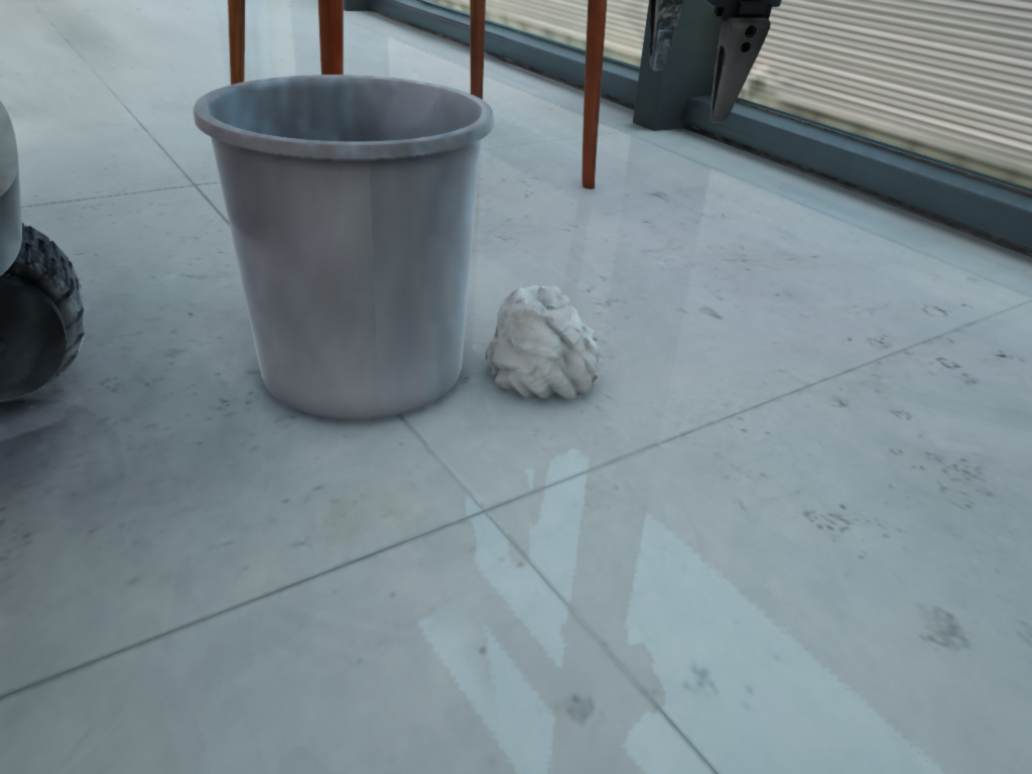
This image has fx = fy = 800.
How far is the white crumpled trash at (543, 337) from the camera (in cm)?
72.8
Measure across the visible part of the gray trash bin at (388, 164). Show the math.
True size: about 31.1 cm
Opposite edges: (343, 74), (343, 418)
Size in the image = 418 - 74 = 344 px
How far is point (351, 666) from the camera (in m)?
0.47
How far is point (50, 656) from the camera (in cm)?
46.6
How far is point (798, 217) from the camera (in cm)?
118.2
